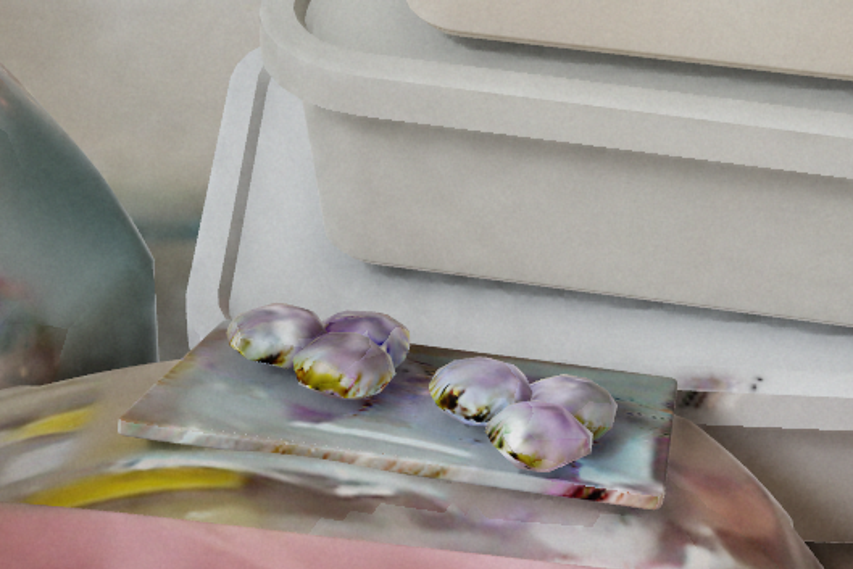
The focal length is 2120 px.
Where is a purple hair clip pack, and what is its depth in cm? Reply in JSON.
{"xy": [299, 398], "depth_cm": 34.7}
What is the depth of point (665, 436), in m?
0.358
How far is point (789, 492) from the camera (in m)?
0.416
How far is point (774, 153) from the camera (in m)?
0.362
